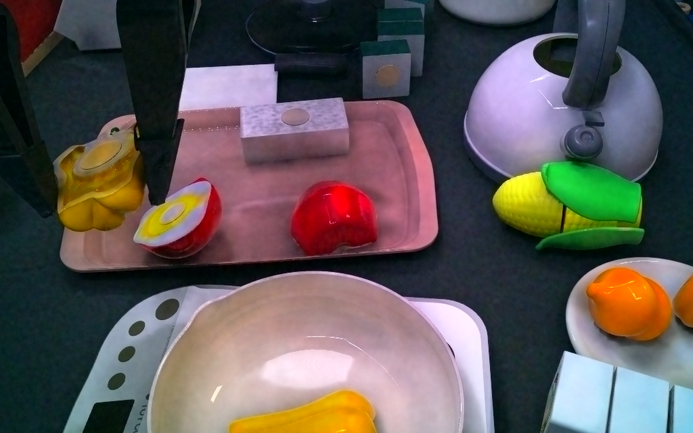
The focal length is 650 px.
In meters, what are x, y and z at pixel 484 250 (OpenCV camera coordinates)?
(0.080, 0.020, 0.378)

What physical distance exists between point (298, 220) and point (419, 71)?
196mm

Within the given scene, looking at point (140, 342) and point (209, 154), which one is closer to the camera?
point (140, 342)

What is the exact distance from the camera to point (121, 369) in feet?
0.966

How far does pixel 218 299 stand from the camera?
273mm

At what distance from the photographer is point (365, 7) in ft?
1.877

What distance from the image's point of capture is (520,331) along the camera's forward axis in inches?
13.28

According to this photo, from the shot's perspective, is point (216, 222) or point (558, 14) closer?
point (216, 222)

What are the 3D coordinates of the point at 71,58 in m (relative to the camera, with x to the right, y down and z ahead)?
(-0.231, -0.133, 0.545)

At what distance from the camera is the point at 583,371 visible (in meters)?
0.276

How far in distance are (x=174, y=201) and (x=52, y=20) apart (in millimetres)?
282

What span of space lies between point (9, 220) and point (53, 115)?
0.113m

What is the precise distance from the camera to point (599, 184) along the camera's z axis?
0.350 meters

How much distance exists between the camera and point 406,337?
0.277m

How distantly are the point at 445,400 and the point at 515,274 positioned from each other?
0.427ft

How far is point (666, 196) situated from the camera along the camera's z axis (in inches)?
16.05

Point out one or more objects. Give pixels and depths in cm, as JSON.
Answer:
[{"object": "grey-white block", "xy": [271, 139], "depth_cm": 42.4}, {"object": "white segmented block", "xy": [565, 405], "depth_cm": 26.5}, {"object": "red tomato", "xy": [340, 214], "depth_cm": 36.5}, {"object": "halved toy food", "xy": [199, 205], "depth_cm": 35.7}]
